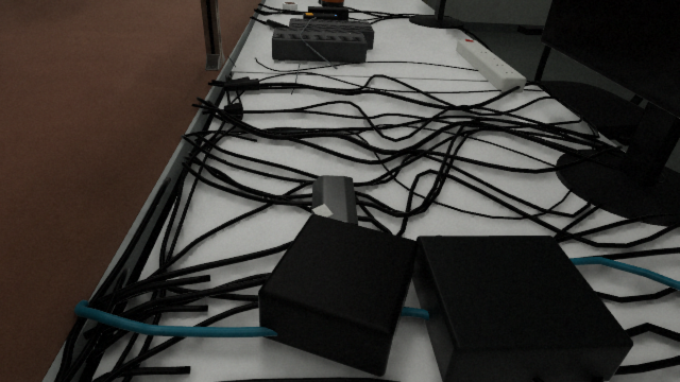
1. Is distance camera to the desk cables at (x=174, y=302) smaller than 16 centimeters?
No
2. Give the 3D distance separating the point at (x=660, y=276) and the desk cables at (x=174, y=302). Report lengths in cm.
47.4
3. Depth reading at the point at (x=561, y=138)? Report lengths in cm.
72.3
4. what is distance between the point at (x=561, y=138) and the point at (x=310, y=196)
Report lengths in cm.
46.0
5. Let me know the depth of the point at (x=95, y=202). Report lengths in cm.
49.6
